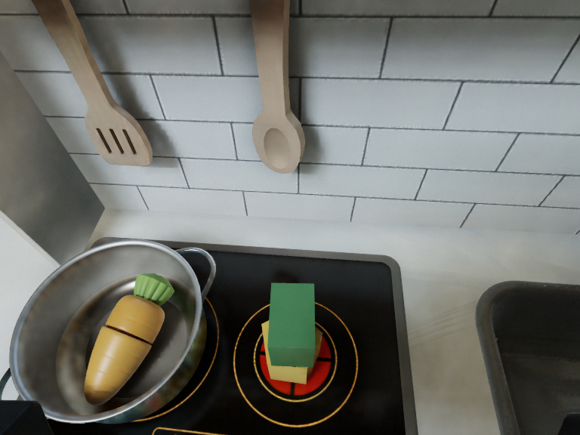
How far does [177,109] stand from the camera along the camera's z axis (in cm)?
25.7

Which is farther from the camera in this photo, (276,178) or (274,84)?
(276,178)

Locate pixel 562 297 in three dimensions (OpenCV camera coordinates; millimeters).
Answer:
(215, 63, 296)

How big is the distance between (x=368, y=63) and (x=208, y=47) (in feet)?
0.319

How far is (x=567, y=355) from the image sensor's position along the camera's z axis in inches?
12.96

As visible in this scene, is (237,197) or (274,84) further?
(237,197)

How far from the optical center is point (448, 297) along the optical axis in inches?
11.72

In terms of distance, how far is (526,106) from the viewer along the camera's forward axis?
23.4 centimetres

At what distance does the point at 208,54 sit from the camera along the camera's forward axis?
0.222 metres

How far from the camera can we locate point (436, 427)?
0.243 metres

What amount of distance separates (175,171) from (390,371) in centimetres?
23.1

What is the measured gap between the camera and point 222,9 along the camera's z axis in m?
0.200

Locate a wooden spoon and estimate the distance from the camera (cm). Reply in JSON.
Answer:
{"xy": [277, 137], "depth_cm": 24.5}

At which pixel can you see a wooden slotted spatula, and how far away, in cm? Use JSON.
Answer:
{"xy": [133, 146], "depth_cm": 26.2}

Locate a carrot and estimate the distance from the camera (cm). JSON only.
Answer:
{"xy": [117, 368], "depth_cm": 23.5}

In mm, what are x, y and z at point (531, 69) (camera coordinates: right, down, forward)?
(138, -85, 214)

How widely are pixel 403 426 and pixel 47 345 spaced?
251 mm

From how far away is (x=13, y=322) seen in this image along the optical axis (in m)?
0.290

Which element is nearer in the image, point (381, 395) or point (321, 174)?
point (381, 395)

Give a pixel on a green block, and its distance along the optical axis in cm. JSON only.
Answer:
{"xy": [285, 331], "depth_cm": 20.1}

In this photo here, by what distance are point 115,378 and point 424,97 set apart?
0.270 meters
